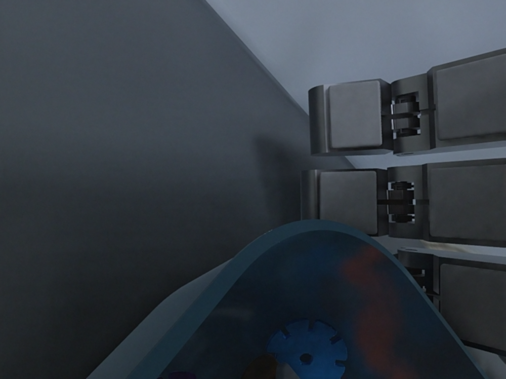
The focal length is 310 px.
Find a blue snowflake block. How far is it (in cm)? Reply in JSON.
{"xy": [296, 345], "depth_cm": 11.9}
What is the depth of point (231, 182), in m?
0.152
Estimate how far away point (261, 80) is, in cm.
19.7
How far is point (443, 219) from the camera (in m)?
0.118
